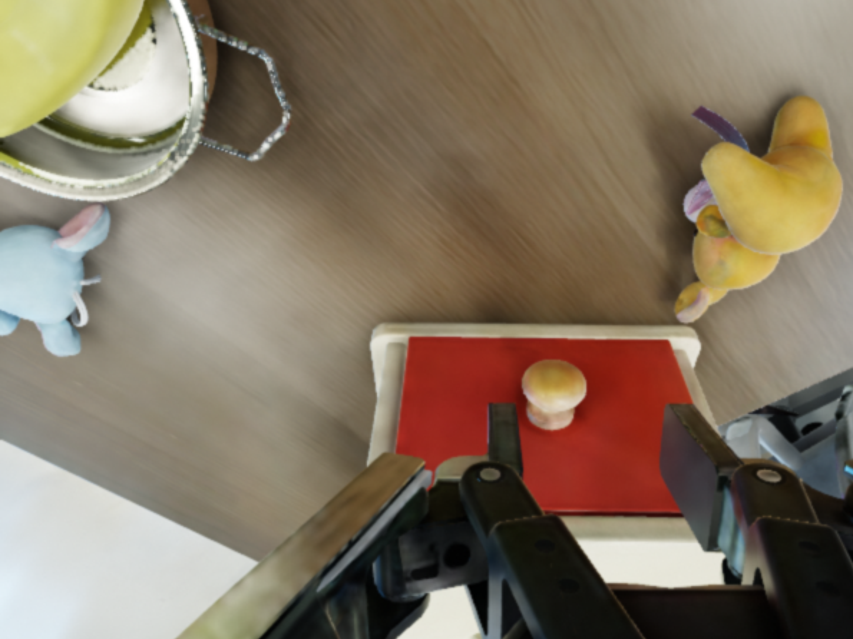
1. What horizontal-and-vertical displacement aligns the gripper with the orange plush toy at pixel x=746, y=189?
Approximately 5.0 centimetres to the right and 6.4 centimetres up.
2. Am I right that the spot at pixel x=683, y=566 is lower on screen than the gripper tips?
Yes.
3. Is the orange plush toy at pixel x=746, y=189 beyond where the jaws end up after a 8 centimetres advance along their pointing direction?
No.
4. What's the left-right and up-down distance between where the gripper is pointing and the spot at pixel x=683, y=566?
Needs 3.8 centimetres to the right and 5.5 centimetres down to point at the spot at pixel x=683, y=566.
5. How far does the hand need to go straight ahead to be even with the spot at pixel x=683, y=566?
1.6 centimetres forward.
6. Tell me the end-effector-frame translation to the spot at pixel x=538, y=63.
Approximately 1.1 centimetres to the left, 10.3 centimetres up and 6.4 centimetres forward.
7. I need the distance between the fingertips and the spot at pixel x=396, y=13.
I'd put it at 14.2 centimetres.
